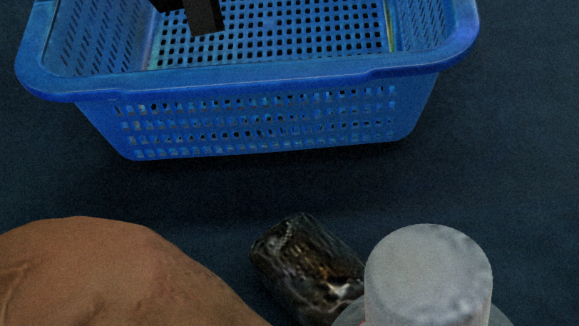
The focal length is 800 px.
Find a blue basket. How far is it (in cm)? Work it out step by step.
Position in the image: (449, 16)
Edges: (14, 66), (452, 66)
Span in the image = 452 − 14 = 438 px
Physical span ≈ 24.2 cm
Distance from the camera = focal length × physical span / span in the image = 800 × 24.2 / 438 = 44.2 cm
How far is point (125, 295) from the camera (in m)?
0.314
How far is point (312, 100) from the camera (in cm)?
46.8
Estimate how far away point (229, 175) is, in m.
0.523
